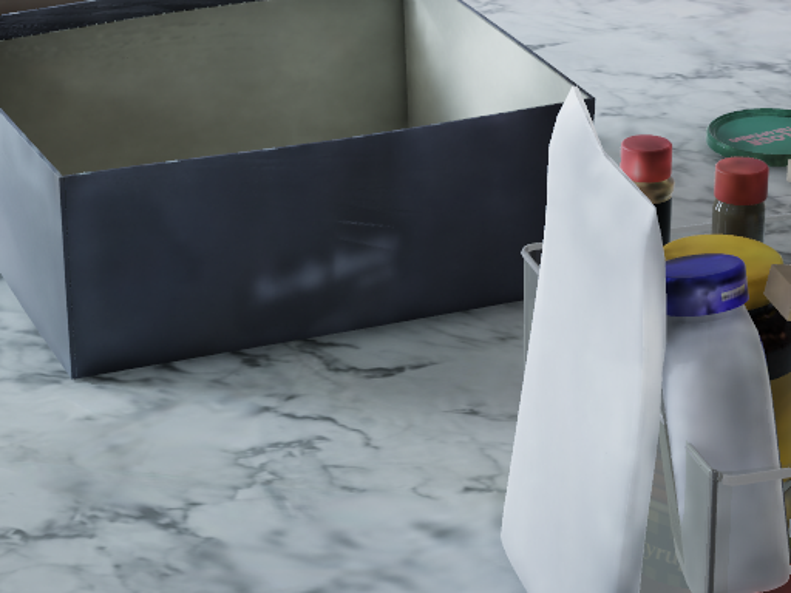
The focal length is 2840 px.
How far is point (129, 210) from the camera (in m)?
1.485
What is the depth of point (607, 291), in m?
1.173
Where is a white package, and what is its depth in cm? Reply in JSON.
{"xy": [607, 467], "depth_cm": 119.7}
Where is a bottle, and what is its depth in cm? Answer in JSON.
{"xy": [719, 355], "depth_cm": 115.4}
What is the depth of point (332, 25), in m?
1.786
